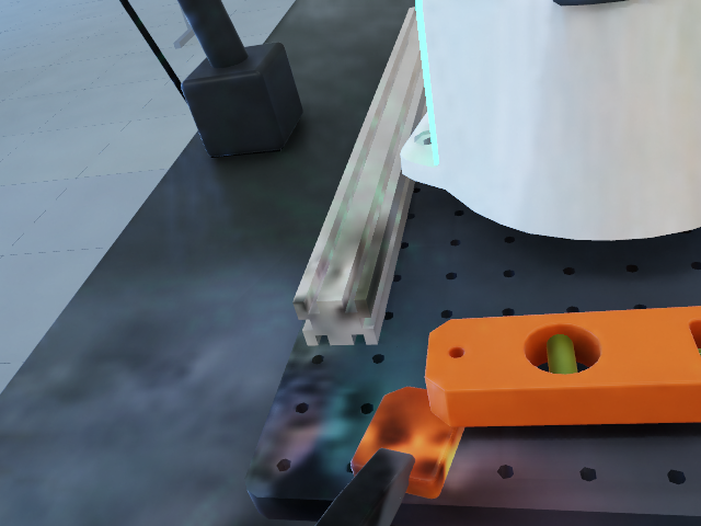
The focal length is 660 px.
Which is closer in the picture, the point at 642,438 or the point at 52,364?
the point at 642,438

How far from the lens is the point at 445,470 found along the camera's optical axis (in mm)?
210

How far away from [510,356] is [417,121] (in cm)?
20.9

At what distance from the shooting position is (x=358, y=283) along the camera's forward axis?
0.909ft

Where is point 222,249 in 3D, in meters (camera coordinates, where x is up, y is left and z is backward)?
(0.008, 0.072, -0.380)

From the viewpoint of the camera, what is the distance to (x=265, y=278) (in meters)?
0.35

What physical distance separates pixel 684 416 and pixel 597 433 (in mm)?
29

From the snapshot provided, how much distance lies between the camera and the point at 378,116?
1.320 ft

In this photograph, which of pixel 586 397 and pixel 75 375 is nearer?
pixel 586 397

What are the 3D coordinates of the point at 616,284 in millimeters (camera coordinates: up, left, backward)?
(-9, -109, -269)

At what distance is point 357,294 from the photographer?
26.1 cm

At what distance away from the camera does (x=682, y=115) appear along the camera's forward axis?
223 millimetres

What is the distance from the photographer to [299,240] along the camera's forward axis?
14.57 inches

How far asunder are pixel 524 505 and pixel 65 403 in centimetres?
20.8

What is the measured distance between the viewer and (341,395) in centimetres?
25.3

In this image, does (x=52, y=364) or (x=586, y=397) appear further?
(x=52, y=364)

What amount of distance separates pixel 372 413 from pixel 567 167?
115 millimetres

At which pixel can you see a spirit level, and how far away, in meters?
(680,381), 0.189 meters
